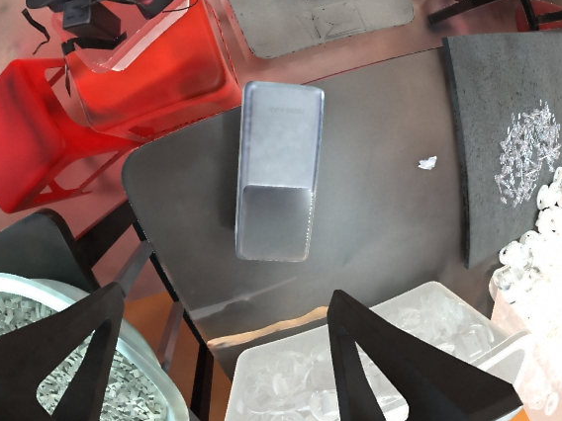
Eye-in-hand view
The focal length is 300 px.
(1) Compute the distance between the fingertips and pixel <225, 294>.
Solution: 7.2 inches
(2) Pixel <181, 146>, left or right of the fingertips, and how much?
Solution: Left by 1.7 inches
(3) How far into the scene is the grey mat located at <488, 60>, counting from the camera?
Solution: 8.1 inches
(4) If I want the jaws centered on pixel <181, 146> vertically in the wrist view, how far up or down do I go?
Solution: Up by 0.7 inches
(5) Align with the grey mat located at <488, 60>: left or right?
Solution: Right
(6) How far in the gripper's pointing direction does pixel <265, 184> lie beyond the fingertips?
Solution: 4.1 inches
